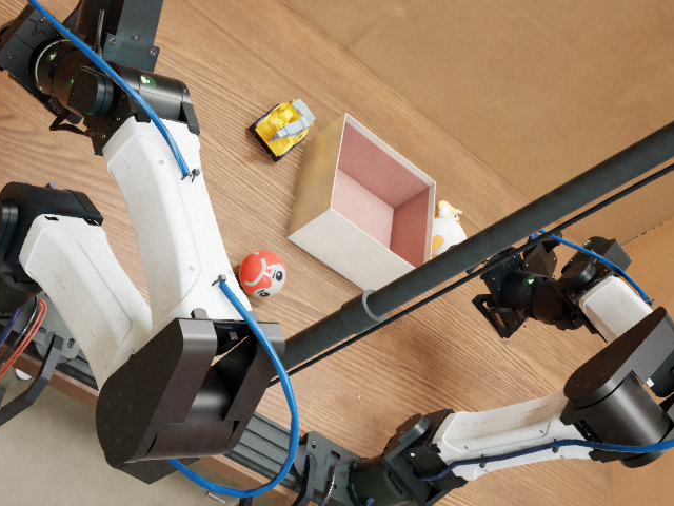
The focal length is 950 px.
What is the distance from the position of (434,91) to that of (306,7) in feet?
0.88

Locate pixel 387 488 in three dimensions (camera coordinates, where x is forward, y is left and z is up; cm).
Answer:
(108.5, -5.7, -27.0)

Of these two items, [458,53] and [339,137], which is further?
[458,53]

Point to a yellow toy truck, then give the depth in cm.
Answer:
(279, 138), 126.0 cm

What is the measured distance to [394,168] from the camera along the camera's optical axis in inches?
56.10

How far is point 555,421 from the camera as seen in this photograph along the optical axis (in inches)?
35.95

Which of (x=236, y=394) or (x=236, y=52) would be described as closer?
(x=236, y=394)

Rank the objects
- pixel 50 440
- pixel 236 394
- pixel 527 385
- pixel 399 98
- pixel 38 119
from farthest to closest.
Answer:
pixel 50 440 → pixel 399 98 → pixel 527 385 → pixel 38 119 → pixel 236 394

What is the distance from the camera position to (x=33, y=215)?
808 mm

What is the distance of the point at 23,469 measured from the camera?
170.5 centimetres

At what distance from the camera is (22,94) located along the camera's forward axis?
3.556 ft

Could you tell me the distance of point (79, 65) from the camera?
75.8 centimetres

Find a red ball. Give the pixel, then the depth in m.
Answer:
(261, 265), 1.158 m

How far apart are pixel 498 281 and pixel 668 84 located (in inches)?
22.80

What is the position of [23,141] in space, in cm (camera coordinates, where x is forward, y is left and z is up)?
(105.6, 35.1, 12.4)

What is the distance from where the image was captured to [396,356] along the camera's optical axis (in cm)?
134.4

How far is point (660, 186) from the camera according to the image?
1755 mm

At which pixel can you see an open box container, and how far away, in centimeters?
(351, 219), 140.5 centimeters

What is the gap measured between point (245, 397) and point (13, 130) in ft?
1.74
